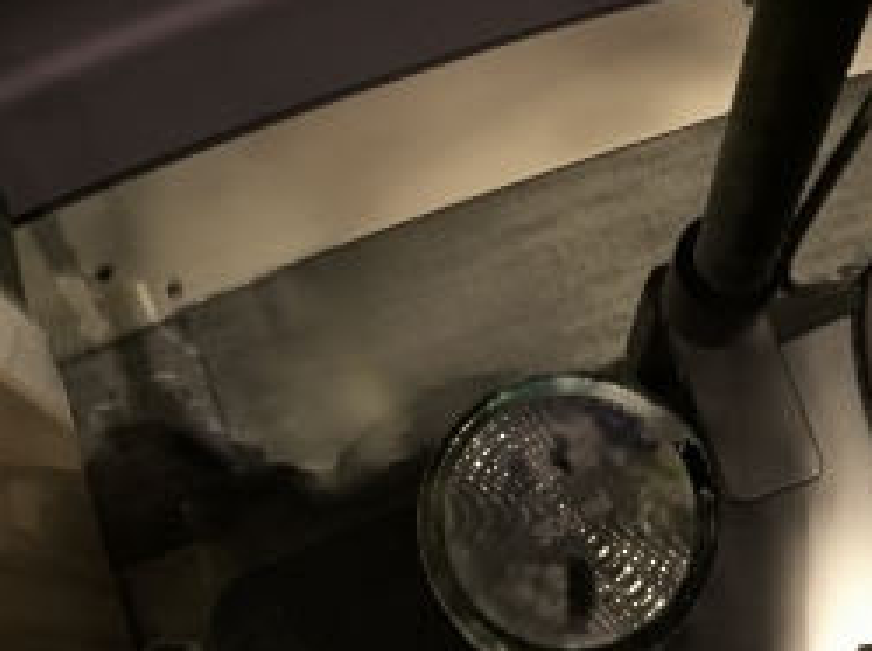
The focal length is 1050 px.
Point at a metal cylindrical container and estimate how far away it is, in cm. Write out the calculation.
Location: (537, 488)
Endpoints: (434, 591), (706, 455)
Span in pixels = sqrt((706 - 434)^2 + (591 - 455)^2) = 304 px
Physical span: about 5.9 cm
Distance = focal length * physical span / span in pixels = 1050 * 5.9 / 304 = 20.4 cm
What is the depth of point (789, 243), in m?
0.235
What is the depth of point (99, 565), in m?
1.174
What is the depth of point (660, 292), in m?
0.282
